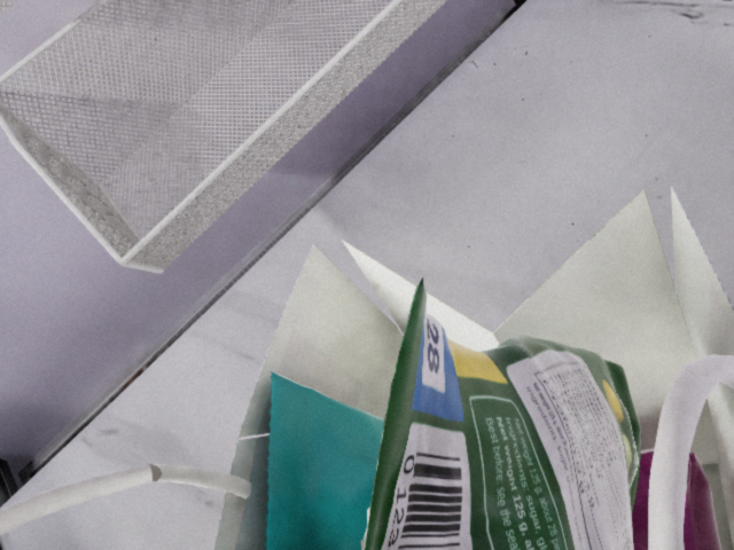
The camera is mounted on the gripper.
Q: Which is the more faraway one, pixel 585,515 or pixel 497,10?
A: pixel 497,10
Q: Give the 3D distance separating pixel 487,233 and pixel 497,10. Use inches.
A: 9.7
Q: closer one? pixel 487,233 / pixel 372,123
A: pixel 487,233
Q: What distance is pixel 719,324 from the camera at? Use inches.
A: 7.8
Q: How much distance separates the camera from pixel 52,220? Use inches.
A: 22.0
Q: i need the depth for pixel 546,242
Use inches.
A: 20.1
